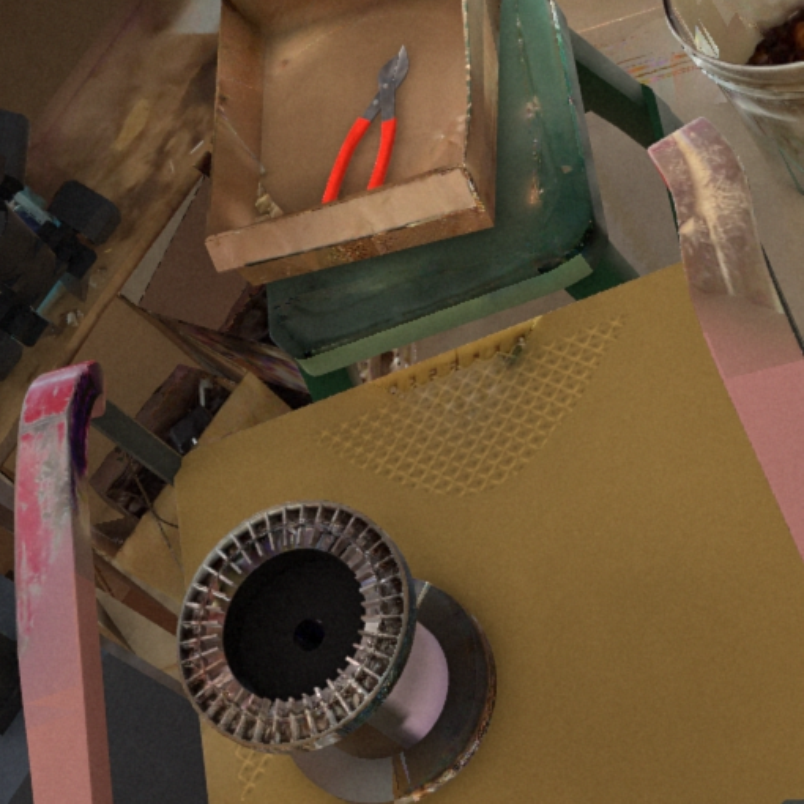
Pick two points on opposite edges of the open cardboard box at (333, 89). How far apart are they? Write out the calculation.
True size ≈ 23.9 cm
Edges: (216, 86), (497, 95)
Size in the image = sqrt((497 - 216)^2 + (95 - 86)^2) = 281 px
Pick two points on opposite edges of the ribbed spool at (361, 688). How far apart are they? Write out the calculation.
True size ≈ 21.4 cm
Edges: (211, 548), (455, 775)
Size in the image = sqrt((455 - 211)^2 + (775 - 548)^2) = 333 px
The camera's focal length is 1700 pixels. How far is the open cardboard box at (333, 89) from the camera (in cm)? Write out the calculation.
Depth = focal length * true size / size in the image = 1700 * 23.9 / 281 = 144.6 cm
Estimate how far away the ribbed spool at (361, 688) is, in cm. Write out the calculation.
Depth = focal length * true size / size in the image = 1700 * 21.4 / 333 = 109.2 cm
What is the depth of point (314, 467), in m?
1.273
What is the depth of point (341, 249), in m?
1.343
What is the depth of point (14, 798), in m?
1.292
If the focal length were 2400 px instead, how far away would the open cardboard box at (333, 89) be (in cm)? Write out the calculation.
Depth = focal length * true size / size in the image = 2400 * 23.9 / 281 = 204.1 cm
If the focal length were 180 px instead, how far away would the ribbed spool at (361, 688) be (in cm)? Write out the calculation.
Depth = focal length * true size / size in the image = 180 * 21.4 / 333 = 11.6 cm
